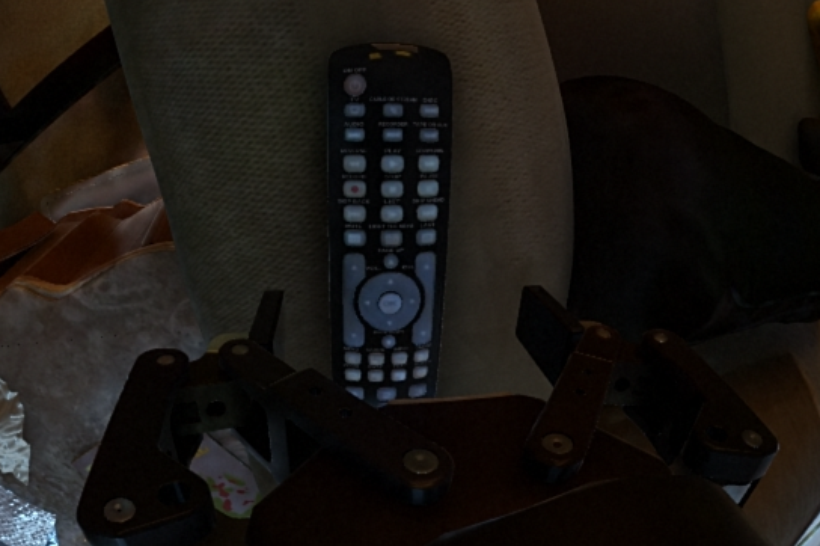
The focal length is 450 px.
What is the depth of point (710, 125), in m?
0.227
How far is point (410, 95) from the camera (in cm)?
16.4
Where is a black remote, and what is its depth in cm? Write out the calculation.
Pixel: (392, 219)
Edges: (328, 225), (449, 225)
Span in pixels = 449 - 328 = 121 px
Actual span: about 4.8 cm
Distance from the camera = focal length * actual span / span in pixels = 450 * 4.8 / 121 = 17.9 cm
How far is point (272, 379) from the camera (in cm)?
9.6
